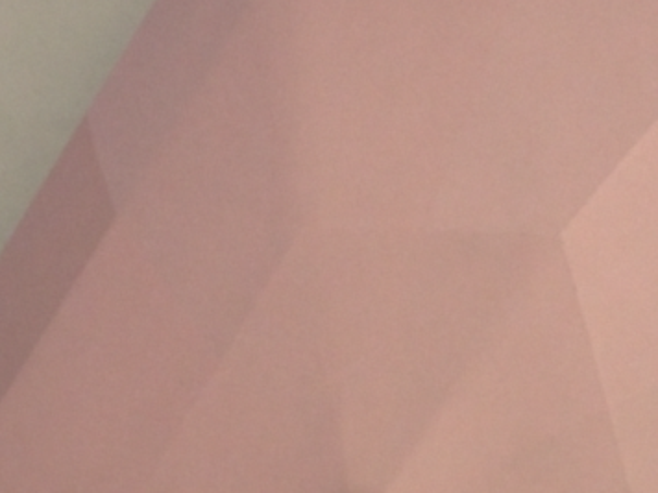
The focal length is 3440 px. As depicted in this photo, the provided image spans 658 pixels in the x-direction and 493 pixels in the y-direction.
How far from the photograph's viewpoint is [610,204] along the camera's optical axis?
1.023 meters

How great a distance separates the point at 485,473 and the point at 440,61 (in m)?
0.146

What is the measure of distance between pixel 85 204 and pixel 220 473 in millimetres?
167

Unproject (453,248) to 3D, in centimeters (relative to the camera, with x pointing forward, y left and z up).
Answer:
(105.7, -3.8, -0.1)

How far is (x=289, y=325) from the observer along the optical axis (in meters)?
1.100

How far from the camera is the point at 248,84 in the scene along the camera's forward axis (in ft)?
3.815

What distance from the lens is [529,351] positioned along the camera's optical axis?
102.6 centimetres

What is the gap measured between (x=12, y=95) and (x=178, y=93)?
14.93 inches

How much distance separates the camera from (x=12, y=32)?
1.589m

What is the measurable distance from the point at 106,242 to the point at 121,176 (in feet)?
0.094

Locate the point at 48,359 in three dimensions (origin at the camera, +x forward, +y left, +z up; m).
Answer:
(1.207, 0.098, -0.040)

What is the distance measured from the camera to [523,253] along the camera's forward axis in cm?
103.6

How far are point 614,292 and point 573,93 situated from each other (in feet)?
0.238

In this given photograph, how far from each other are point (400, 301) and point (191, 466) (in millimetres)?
102

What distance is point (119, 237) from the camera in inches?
47.13

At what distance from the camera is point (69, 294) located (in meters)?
1.211

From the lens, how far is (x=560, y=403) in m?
1.014

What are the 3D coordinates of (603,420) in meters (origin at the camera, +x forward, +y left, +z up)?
(1.003, -0.080, -0.051)
